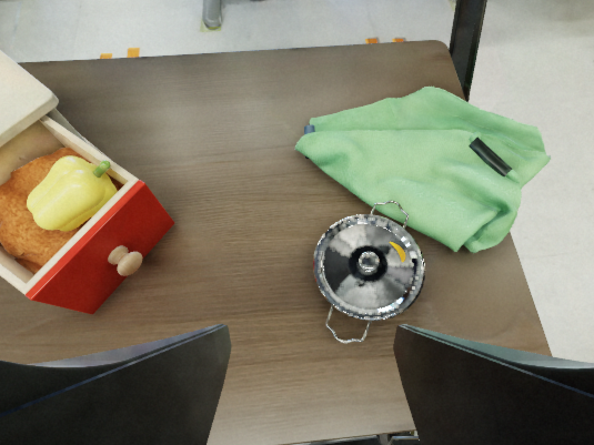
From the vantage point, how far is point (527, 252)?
1095 millimetres

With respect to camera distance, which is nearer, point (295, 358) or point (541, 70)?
point (295, 358)

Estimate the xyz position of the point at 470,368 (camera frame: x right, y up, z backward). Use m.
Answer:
(0.033, -0.028, -0.066)

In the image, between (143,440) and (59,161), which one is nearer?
(143,440)

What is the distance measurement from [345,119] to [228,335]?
35.1 centimetres

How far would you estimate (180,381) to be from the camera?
0.08 metres

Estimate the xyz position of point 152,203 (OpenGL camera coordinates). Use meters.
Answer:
(-0.127, 0.016, -0.316)

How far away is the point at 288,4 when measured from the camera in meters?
1.56

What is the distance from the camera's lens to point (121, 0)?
1578mm

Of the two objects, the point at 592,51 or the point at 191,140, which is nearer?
the point at 191,140

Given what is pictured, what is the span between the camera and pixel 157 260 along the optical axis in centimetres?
35.6

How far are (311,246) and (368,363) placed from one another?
0.400 feet

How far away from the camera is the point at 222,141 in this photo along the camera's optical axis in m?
0.41

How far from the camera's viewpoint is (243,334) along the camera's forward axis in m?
0.33

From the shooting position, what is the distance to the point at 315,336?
32.2cm

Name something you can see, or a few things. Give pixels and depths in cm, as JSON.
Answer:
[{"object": "green cloth", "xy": [379, 149], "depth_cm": 38.7}, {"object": "silver pot lid", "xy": [365, 266], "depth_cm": 30.4}, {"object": "yellow pepper", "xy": [64, 208], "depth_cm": 27.6}]

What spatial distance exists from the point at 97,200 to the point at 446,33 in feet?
5.35

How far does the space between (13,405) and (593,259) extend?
4.681 feet
